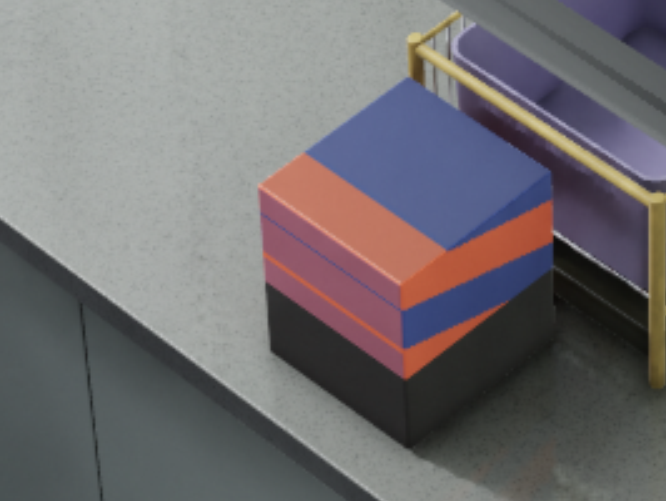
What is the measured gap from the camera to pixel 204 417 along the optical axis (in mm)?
4569

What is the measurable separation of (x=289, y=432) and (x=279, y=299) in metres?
0.113

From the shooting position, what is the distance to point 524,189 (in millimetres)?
4338

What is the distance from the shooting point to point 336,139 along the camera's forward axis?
4.388m

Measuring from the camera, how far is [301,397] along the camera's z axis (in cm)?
446.3

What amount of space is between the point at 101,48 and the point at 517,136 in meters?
0.506

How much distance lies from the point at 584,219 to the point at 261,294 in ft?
1.003

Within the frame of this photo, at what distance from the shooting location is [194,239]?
4.599 meters

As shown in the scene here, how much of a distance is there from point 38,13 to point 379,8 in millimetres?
314

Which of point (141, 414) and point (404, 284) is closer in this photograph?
point (404, 284)

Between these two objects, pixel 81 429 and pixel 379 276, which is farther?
pixel 81 429

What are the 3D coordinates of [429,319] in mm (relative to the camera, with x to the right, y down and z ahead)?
(80, 57, 4327)

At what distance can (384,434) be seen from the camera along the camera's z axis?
4.429 m

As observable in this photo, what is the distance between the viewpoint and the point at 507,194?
14.220 ft

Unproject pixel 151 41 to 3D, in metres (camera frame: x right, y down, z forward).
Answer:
(-0.166, -0.192, 4.777)

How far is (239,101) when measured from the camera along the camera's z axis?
4.718 m
